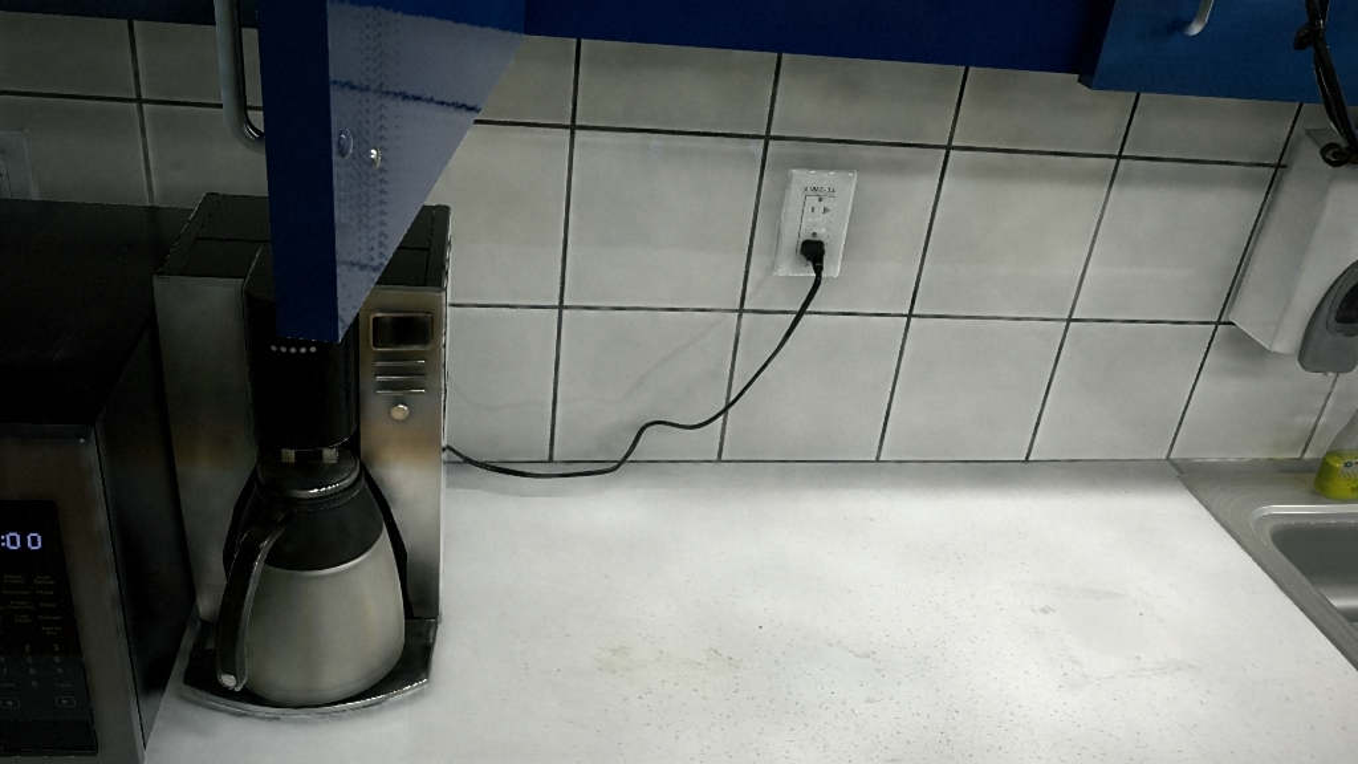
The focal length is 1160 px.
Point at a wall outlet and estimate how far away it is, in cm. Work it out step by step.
Position in the image: (808, 202)
Edges: (781, 216), (847, 227)
Apparent span = sqrt((847 - 781)^2 + (227 - 216)^2) = 67 px
Real span ≈ 7.6 cm
Distance = focal length * real span / apparent span = 1160 * 7.6 / 67 = 131.6 cm
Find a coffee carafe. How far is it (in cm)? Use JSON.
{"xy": [312, 642], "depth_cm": 94.8}
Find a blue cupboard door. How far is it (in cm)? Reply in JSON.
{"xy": [381, 130], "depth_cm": 41.9}
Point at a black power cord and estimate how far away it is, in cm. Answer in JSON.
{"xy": [539, 476], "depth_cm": 126.4}
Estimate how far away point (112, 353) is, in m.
0.824
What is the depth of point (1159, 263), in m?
1.363
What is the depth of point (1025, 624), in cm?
119.8
